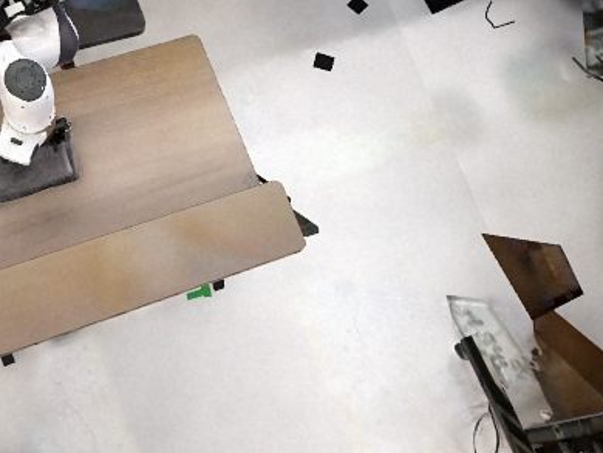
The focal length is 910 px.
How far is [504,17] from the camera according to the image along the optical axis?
3011 millimetres

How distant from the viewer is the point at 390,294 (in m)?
2.641

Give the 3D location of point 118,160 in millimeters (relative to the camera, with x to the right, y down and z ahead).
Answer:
(-373, -135, 1836)

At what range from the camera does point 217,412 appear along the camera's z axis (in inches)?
95.81

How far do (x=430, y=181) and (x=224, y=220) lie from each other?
1.194m

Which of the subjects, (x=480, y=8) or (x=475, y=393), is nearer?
(x=475, y=393)

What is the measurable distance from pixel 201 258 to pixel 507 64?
163.7 cm

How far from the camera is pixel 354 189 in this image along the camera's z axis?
271.4cm

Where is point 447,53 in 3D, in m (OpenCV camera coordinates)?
(0.463, -0.550, 2.923)

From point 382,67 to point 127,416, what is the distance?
1314mm

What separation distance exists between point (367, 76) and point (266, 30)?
34.2 centimetres

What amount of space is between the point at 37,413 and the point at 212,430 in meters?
0.458

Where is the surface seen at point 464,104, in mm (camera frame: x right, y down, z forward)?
(508, -382, 2881)

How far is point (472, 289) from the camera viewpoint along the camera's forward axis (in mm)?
2702

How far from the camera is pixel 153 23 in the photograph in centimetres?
272.8

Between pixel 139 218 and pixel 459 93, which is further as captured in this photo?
pixel 459 93

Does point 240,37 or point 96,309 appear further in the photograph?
point 240,37

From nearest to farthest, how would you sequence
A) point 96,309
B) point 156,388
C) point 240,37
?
point 96,309 → point 156,388 → point 240,37

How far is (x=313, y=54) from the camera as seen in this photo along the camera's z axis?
281.6 centimetres

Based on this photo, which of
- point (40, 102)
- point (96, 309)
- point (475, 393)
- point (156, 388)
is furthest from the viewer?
point (475, 393)

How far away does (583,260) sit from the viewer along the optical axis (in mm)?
2811

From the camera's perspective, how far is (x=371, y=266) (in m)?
2.654

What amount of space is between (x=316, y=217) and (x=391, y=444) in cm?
67.2
